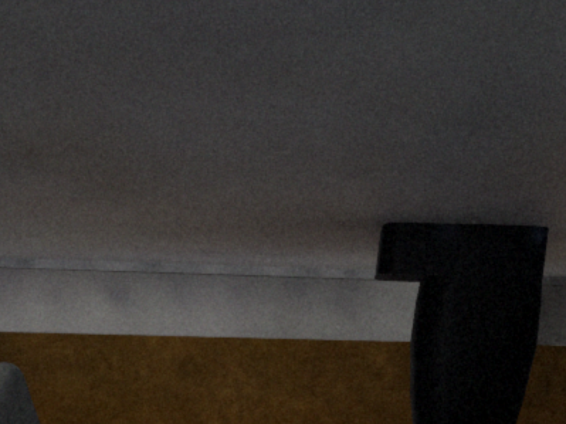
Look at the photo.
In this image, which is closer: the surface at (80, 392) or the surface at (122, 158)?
surface at (122, 158)
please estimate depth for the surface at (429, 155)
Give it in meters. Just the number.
0.091
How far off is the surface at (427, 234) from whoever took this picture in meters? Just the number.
0.144
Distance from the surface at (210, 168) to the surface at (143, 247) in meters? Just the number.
0.108
